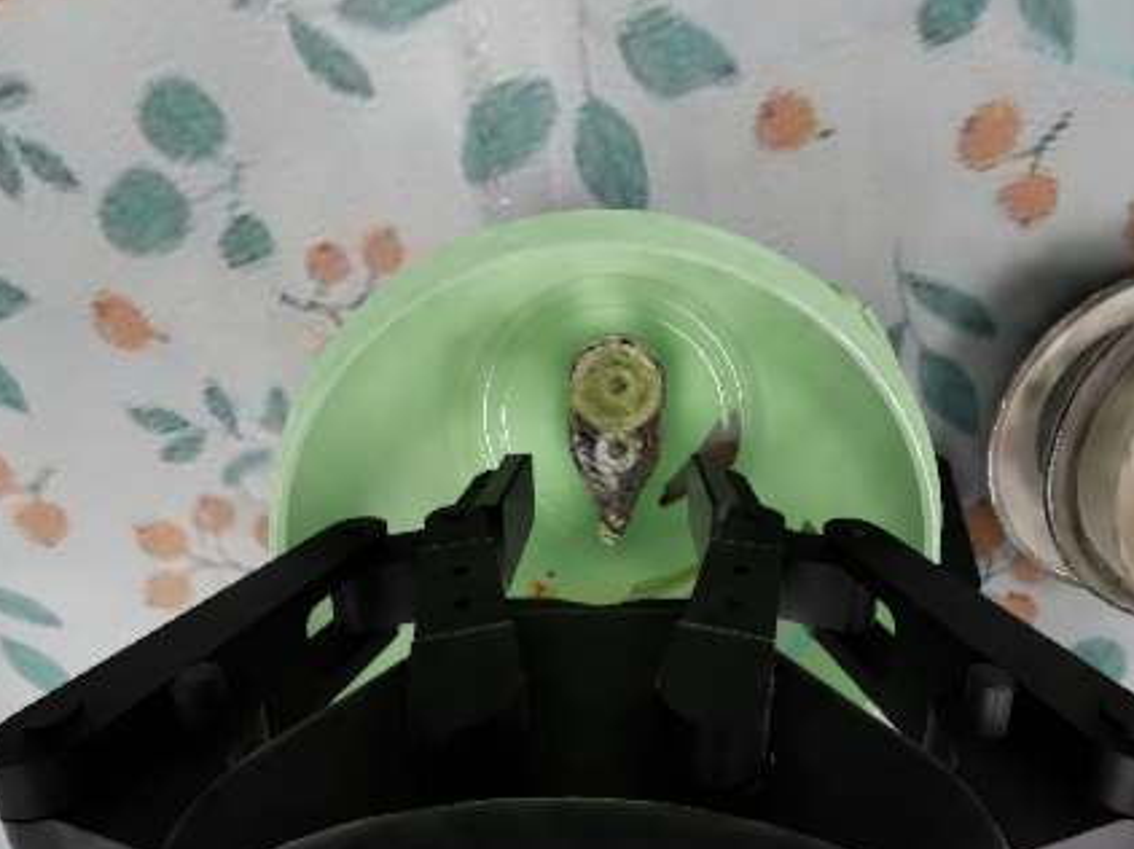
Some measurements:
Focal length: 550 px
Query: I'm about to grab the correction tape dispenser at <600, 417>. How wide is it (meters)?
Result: 0.038 m
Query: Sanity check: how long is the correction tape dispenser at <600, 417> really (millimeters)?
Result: 88 mm
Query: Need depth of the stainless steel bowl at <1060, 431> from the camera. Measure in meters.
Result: 0.183 m
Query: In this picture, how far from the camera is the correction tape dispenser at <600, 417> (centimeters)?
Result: 21.4 cm
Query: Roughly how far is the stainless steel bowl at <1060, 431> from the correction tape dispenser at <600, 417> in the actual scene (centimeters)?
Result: 15.7 cm
